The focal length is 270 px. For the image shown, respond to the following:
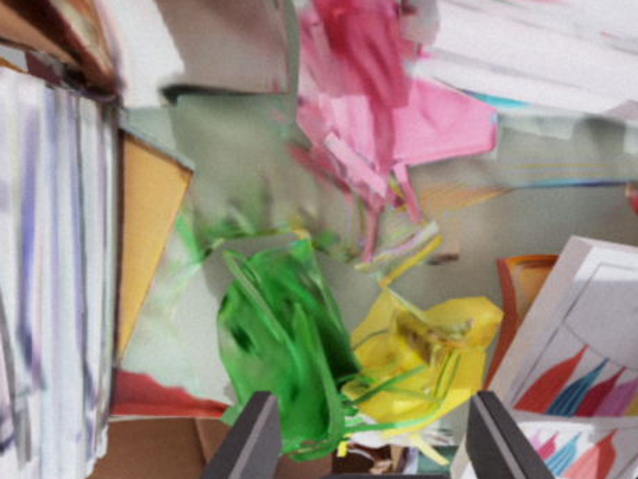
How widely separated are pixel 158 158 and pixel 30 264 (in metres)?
0.116

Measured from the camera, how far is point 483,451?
3.09 inches

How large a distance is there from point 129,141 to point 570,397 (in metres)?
0.422

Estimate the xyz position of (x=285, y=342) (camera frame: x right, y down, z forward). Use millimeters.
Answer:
(-21, 91, 232)

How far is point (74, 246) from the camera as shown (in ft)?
0.802

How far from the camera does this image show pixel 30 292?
240 millimetres

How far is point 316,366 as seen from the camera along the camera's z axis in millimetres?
219

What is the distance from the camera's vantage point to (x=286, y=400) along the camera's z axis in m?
0.217

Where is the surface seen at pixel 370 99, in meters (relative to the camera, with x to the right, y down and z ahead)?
(0.044, -0.098, 0.203)

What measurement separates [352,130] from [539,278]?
0.618 feet

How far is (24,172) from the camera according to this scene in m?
0.228

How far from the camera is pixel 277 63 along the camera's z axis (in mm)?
234

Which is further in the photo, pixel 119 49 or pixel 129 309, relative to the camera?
pixel 129 309

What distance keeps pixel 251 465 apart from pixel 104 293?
253 mm

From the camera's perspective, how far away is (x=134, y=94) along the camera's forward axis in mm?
263

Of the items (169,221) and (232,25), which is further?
(169,221)
